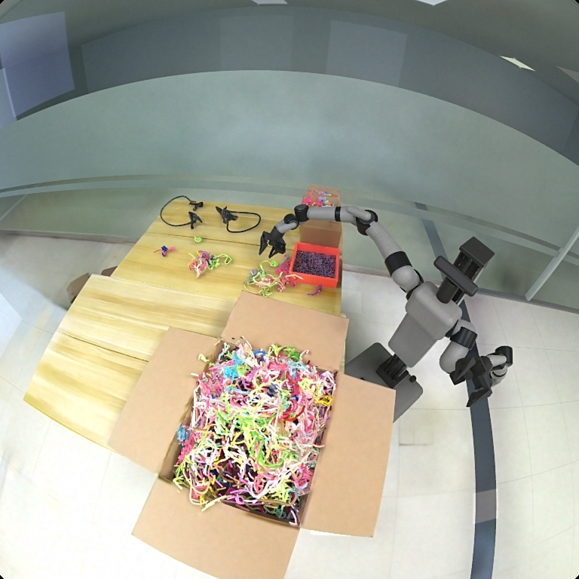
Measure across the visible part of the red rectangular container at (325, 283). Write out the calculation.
Actual span ~ 23.3 cm
Edge pixels: (291, 261), (338, 268)
Span in the image = sqrt((338 - 291)**2 + (268 - 261)**2) = 48 px
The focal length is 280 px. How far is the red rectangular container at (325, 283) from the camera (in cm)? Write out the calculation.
Distance = focal length * actual span / span in the image = 280 * 23.3 / 48 = 135.9 cm
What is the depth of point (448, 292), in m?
0.851
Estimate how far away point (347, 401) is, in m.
0.794
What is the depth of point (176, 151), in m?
1.822
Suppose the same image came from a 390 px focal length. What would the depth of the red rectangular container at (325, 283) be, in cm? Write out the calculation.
Distance = focal length * actual span / span in the image = 390 * 23.3 / 48 = 189.3 cm
